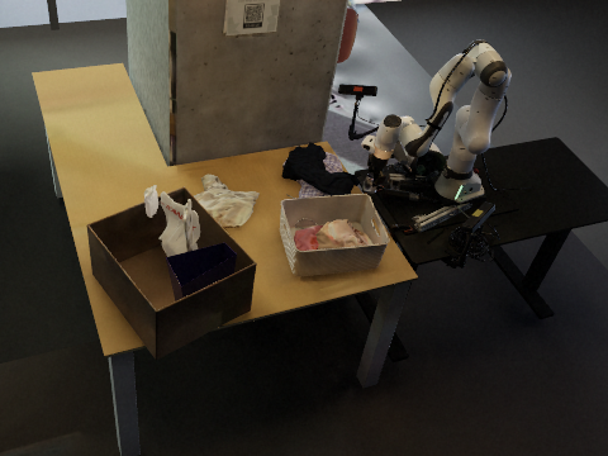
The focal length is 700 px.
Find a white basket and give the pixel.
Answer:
(352, 209)

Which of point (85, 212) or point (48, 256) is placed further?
point (48, 256)

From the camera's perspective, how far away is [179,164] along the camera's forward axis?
3144mm

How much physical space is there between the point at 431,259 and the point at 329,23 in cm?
107.1

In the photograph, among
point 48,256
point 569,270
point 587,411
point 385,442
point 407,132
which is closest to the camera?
point 407,132

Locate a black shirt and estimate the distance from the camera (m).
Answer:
(312, 158), 3.141 m

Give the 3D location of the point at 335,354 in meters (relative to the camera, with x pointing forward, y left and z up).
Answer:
(3.496, -0.154, -0.626)

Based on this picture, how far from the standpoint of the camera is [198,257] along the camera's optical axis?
245.9 centimetres

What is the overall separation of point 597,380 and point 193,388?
203.4cm

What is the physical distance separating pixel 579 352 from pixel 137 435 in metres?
2.296

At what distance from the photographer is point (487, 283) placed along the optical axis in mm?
3981

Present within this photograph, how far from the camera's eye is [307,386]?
131.45 inches

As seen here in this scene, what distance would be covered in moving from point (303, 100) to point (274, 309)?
41.07 inches

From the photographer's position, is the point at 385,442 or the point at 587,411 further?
the point at 587,411

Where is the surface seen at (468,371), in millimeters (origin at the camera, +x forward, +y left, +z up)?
(3525, -820, -719)

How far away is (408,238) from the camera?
9.842 ft

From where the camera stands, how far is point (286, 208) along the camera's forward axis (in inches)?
112.59

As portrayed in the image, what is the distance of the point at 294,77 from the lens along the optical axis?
3.069 m

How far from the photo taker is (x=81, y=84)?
3.482 m
